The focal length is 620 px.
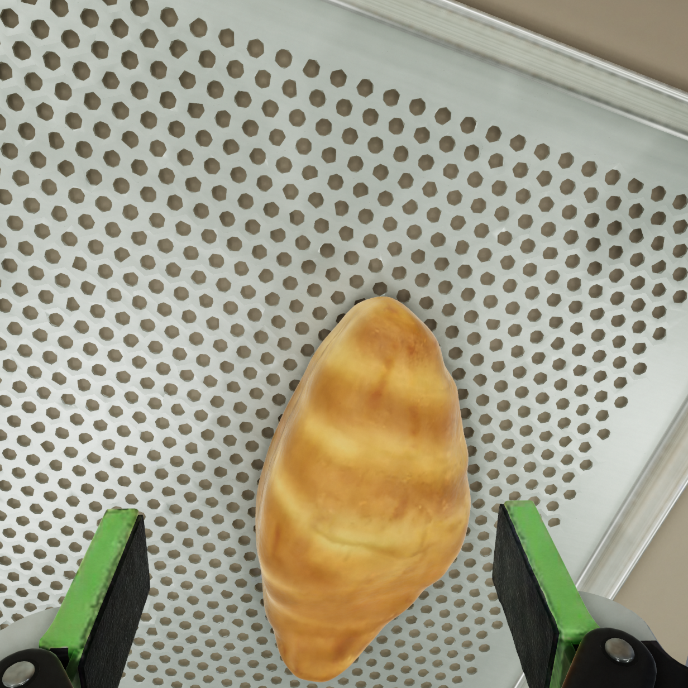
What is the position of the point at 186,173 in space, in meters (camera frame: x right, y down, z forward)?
(-0.047, -0.051, 0.185)

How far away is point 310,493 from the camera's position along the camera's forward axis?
18.5 cm

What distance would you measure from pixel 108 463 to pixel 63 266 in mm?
73

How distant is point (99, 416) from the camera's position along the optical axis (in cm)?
21.6

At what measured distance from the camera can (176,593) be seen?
251 millimetres

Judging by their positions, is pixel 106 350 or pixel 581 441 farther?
pixel 581 441

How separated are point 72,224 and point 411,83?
0.362 feet

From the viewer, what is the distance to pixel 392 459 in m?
0.181

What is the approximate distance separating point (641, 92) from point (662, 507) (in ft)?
0.480

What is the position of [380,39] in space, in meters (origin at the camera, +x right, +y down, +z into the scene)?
(0.010, -0.086, 0.173)

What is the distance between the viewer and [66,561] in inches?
9.54

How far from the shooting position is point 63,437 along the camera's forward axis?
22.1 cm

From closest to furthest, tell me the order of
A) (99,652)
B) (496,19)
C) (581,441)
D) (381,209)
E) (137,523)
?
1. (99,652)
2. (137,523)
3. (496,19)
4. (381,209)
5. (581,441)

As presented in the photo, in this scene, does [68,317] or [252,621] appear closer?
[68,317]

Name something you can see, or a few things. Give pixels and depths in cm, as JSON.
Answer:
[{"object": "brown bread", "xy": [388, 429], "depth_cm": 17.8}, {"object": "silver perforated metal tray", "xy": [593, 103], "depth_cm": 18.1}]

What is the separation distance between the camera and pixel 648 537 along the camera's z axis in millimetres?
231

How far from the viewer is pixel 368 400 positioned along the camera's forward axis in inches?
6.98

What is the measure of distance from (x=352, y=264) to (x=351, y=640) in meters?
0.141
